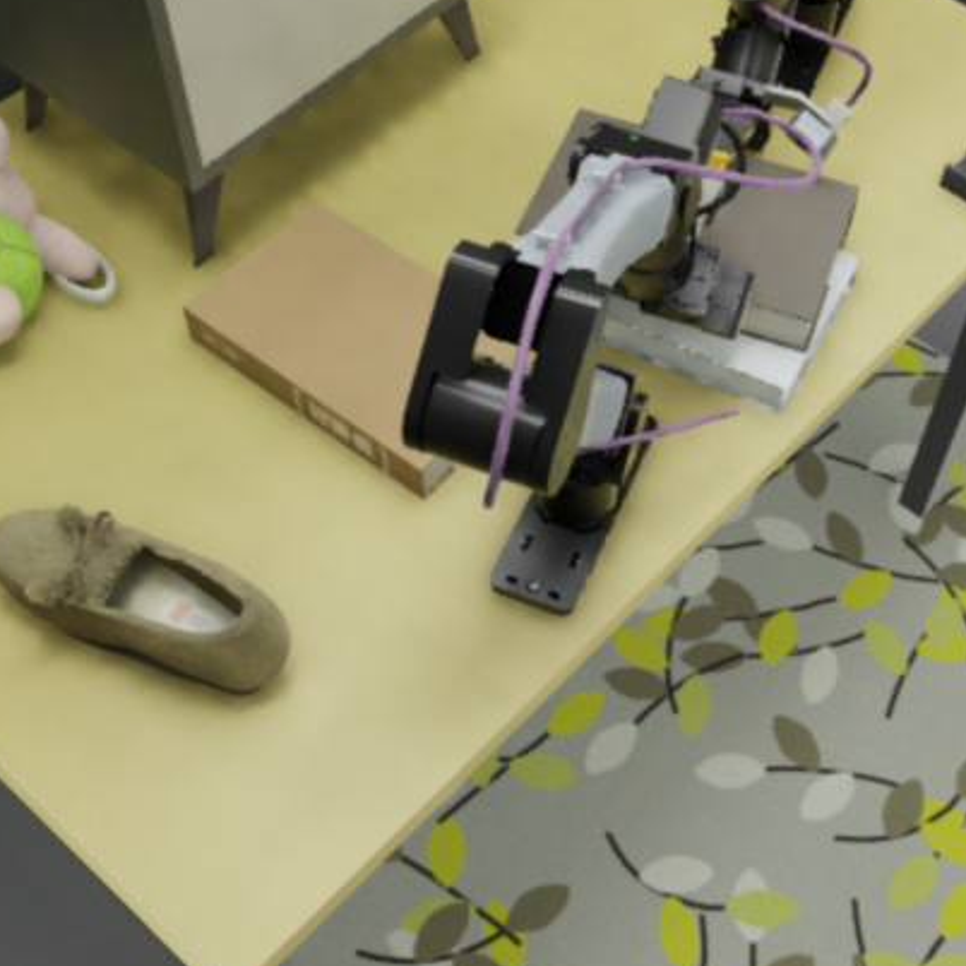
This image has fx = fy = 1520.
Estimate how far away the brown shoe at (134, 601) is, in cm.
112.5
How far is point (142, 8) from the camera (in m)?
1.090
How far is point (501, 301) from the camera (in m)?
0.876
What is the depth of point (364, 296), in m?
1.286
